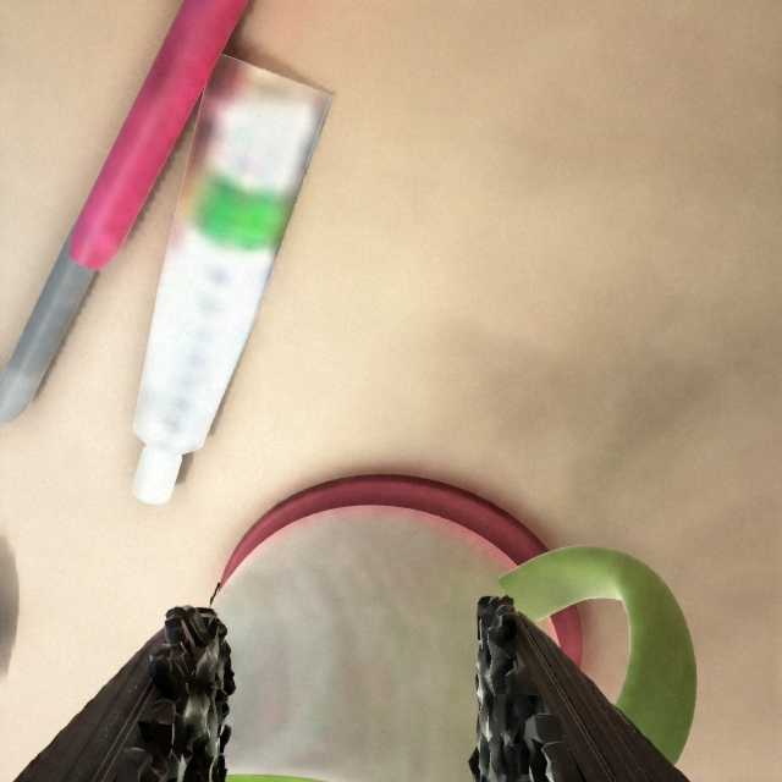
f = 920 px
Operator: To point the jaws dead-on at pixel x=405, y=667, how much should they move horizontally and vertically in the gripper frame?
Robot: 0.8 cm to the right / 4.4 cm down
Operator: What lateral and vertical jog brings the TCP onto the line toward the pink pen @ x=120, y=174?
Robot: 4.4 cm to the left / 2.1 cm up
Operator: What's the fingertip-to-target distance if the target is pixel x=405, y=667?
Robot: 6.1 cm
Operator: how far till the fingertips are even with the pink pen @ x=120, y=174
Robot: 10.8 cm
